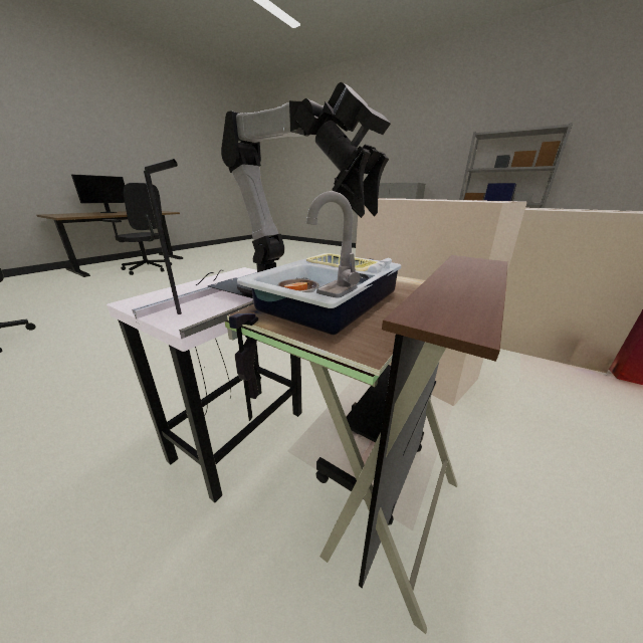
Which sits in front relative to the camera, the spot at pixel (221, 457) or the toy sink at pixel (333, 296)?
the toy sink at pixel (333, 296)
Need depth of the spot at pixel (238, 326) from the camera. (in inches)
21.6 in
which one closer to camera, the spot at pixel (375, 436) or the spot at pixel (253, 395)?
the spot at pixel (253, 395)
Would you say the spot at pixel (327, 256) lies more than 20 in from where the camera is?
yes
Quick check: how far is the toy sink at pixel (333, 296) from the spot at pixel (238, 326) in inches?
7.9 in
Can you measure the spot at pixel (155, 207) to the spot at pixel (253, 395) in inches?
20.0 in
From the camera's viewpoint, is the spot at pixel (155, 207) closer in than the spot at pixel (197, 404)?
yes
